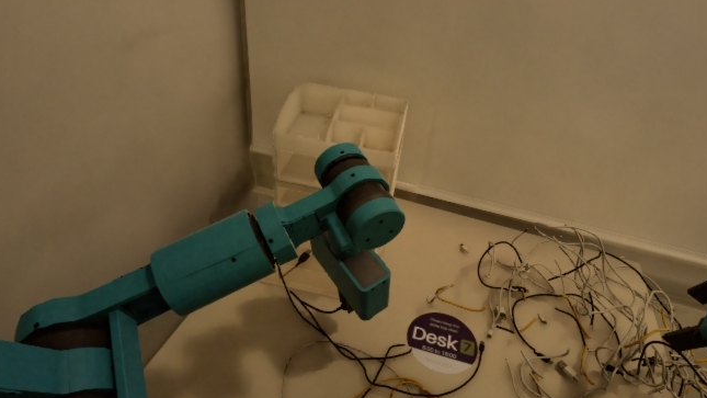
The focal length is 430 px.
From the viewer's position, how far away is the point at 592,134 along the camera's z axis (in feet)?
2.779

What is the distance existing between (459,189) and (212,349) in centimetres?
62.6

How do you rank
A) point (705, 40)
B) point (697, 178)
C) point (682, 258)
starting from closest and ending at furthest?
point (705, 40)
point (697, 178)
point (682, 258)

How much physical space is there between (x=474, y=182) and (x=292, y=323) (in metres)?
0.517

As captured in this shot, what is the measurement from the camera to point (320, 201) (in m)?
0.413

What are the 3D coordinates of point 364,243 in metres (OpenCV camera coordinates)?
(0.011, 0.042, 0.411)

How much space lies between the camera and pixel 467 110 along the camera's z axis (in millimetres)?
901

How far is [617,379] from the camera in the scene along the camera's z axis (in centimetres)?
71.2

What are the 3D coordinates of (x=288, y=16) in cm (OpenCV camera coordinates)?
(-13.5, -38.3, 91.5)

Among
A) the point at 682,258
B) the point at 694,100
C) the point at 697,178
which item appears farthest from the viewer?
the point at 682,258

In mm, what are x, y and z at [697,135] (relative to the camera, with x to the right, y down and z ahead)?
(636, -118, 788)

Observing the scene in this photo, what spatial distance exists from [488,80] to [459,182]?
245mm

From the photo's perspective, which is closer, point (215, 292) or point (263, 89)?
point (215, 292)

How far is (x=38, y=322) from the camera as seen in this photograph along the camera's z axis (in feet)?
1.197

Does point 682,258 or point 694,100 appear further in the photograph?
point 682,258

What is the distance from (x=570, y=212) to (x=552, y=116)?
23.3 centimetres

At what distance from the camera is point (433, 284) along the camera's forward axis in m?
0.851

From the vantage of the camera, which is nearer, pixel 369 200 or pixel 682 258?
pixel 369 200

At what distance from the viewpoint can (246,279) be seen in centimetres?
39.8

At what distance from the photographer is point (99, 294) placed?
1.271ft

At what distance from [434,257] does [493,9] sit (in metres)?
0.492

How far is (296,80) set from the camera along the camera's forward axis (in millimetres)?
991

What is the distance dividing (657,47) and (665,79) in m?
0.061
